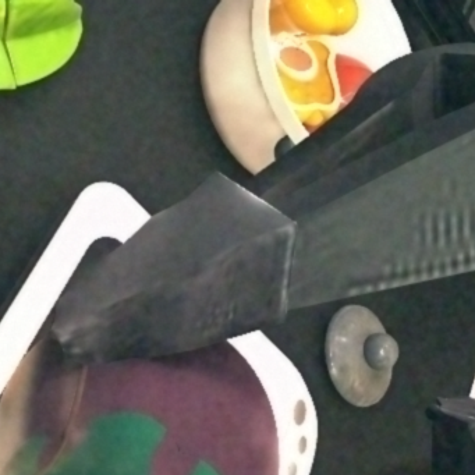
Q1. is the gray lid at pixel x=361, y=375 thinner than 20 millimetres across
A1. no

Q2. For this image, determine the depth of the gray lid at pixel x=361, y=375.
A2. 21.0 inches

